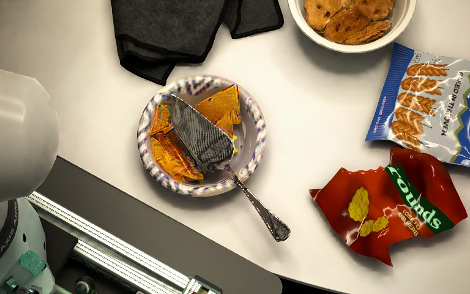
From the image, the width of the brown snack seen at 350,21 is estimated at 3 cm.
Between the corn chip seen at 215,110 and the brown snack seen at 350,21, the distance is 20 cm.
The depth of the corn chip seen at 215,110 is 145 cm.
